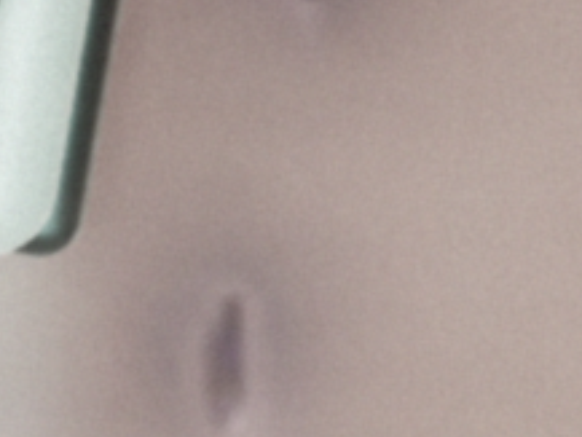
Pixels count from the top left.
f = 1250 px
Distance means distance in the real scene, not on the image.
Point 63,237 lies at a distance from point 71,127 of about 6.8 centimetres.
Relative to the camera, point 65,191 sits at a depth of 76.0 centimetres.
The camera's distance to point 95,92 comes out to 76.0 centimetres.
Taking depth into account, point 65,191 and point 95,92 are 6.3 centimetres apart.
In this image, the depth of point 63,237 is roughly 76.8 centimetres.
